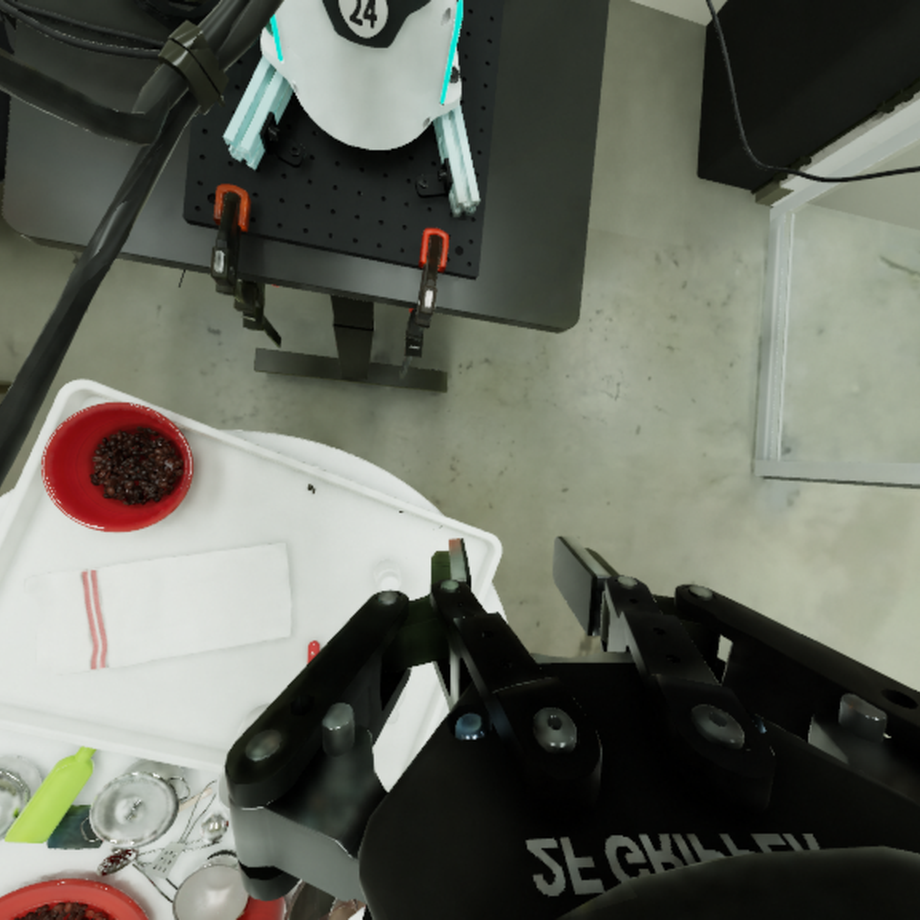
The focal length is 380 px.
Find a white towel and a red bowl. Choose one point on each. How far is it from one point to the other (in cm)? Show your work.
White towel: at (240, 599), depth ≈ 54.8 cm
Red bowl: at (69, 470), depth ≈ 47.5 cm
Gap across the image ≈ 25.9 cm
Depth gap = 54.8 − 47.5 = 7.3 cm
Straight-line distance = √(gap across the image² + depth gap²) = √(25.9² + 7.3²) = 26.9 cm
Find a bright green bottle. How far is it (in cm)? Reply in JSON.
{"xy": [59, 793], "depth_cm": 48.8}
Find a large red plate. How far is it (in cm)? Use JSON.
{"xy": [47, 893], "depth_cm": 49.7}
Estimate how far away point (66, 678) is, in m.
0.510
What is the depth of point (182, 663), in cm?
53.8
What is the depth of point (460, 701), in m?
0.075
